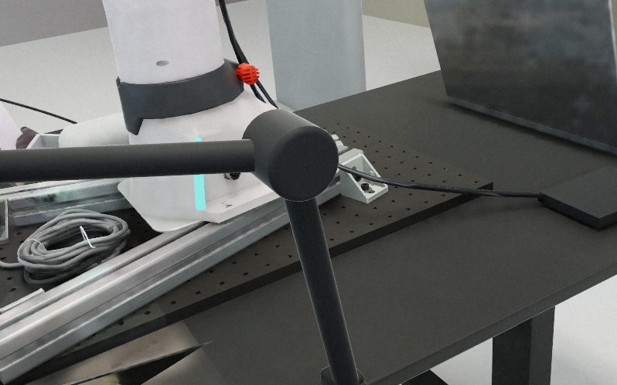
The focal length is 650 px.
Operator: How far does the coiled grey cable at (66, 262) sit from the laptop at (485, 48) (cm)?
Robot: About 62.6 cm apart.
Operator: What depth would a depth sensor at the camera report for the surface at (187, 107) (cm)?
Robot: Maybe 62.0 cm.
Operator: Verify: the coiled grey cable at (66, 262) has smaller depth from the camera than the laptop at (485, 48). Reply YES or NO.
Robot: YES
